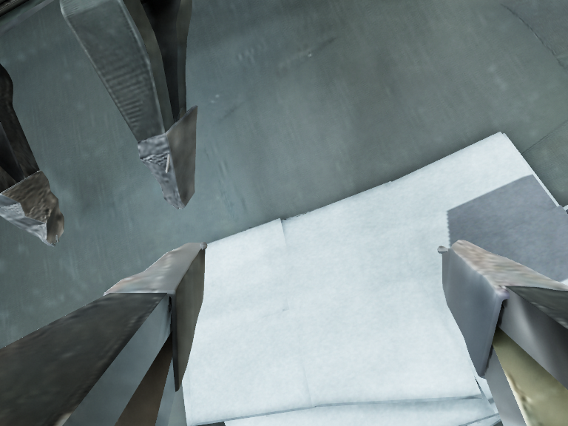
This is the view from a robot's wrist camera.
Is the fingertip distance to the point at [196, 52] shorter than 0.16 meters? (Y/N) N
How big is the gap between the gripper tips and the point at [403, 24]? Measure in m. About 0.305 meters from the point at [403, 24].
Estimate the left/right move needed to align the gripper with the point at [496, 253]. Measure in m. Roughly 0.112 meters right for the point at [496, 253].
